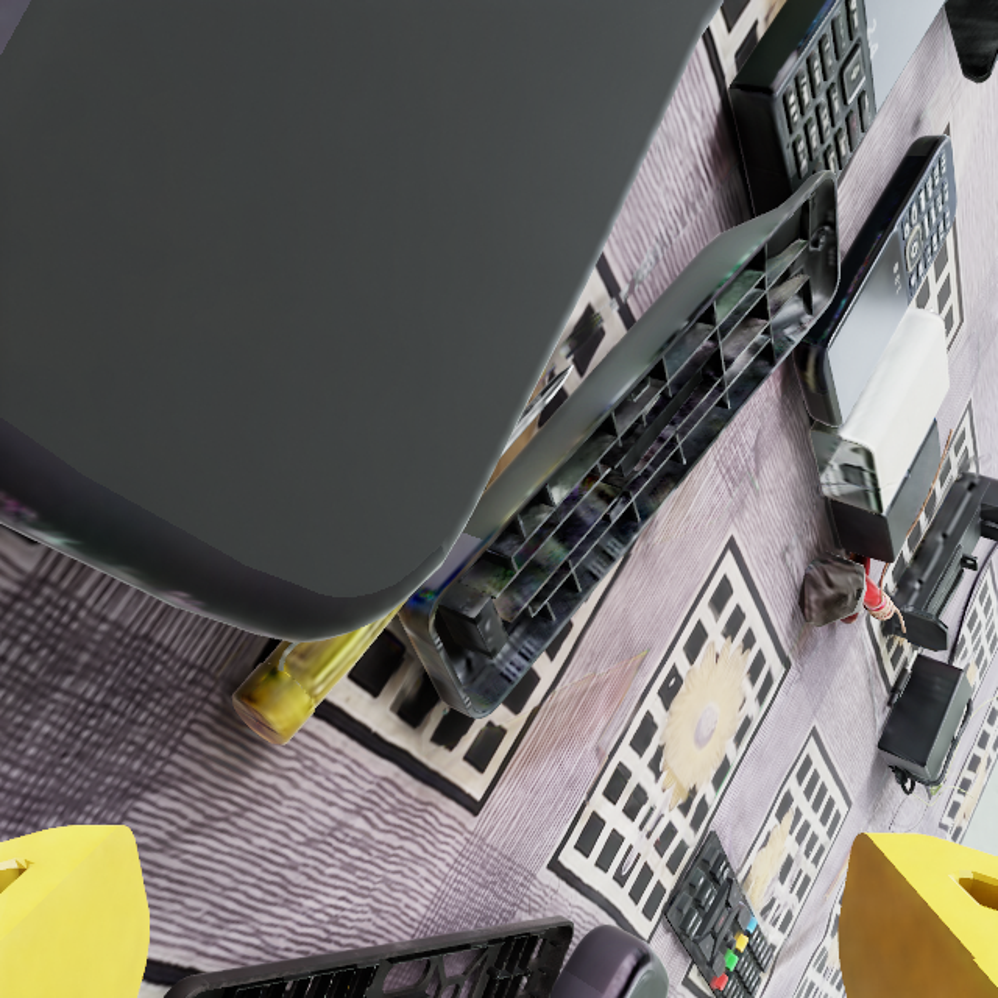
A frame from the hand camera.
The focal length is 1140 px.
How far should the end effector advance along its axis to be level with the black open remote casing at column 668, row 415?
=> 225 mm.
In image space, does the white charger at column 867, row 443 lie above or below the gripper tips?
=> In the picture, the white charger at column 867, row 443 is above the gripper tips.
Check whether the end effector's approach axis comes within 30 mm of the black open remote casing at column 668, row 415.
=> no
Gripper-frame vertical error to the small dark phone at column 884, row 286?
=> In the end effector's frame, the vertical correction needed to align with the small dark phone at column 884, row 286 is 56 mm down.
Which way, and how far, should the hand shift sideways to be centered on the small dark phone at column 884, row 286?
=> About 141 mm to the right.
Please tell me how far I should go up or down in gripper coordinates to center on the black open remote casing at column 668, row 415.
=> The TCP, moving up or down in the tool frame to center on the black open remote casing at column 668, row 415, needs to go 56 mm down.
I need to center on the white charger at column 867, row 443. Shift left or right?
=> Hmm, right.
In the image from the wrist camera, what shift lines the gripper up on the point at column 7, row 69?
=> Slide 52 mm to the left and 55 mm up.
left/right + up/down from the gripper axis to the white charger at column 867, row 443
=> In the gripper's own frame, pointing the fingers straight at the white charger at column 867, row 443 calls for a shift of 136 mm to the right and 110 mm down.
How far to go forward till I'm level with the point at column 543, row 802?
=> Around 208 mm forward.
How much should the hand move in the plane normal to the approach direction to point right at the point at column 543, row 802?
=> Aligning the claw with the point at column 543, row 802 in the end effector's frame takes 12 mm to the right and 183 mm down.
